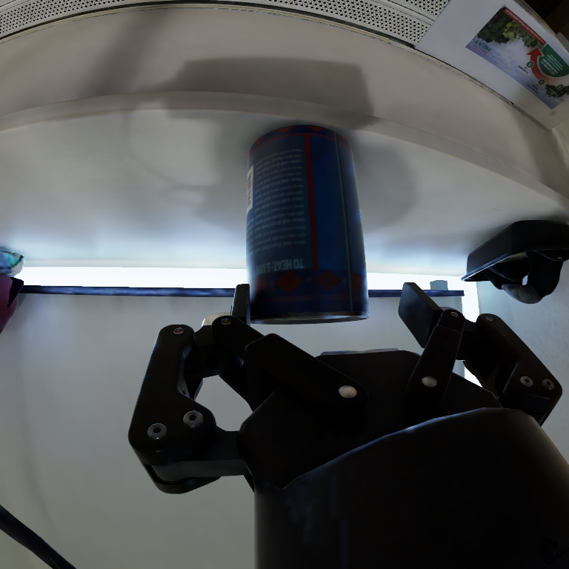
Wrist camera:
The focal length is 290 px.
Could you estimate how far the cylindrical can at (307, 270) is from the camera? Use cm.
The cylindrical can at (307, 270) sits about 14 cm away.
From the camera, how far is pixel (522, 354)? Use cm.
9 cm from the camera.
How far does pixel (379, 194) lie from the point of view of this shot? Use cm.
Its depth is about 25 cm.
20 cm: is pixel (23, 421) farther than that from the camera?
yes
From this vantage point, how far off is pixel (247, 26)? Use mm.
The camera is 189 mm from pixel (247, 26).
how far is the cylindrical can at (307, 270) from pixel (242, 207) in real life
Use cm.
Approximately 16 cm.
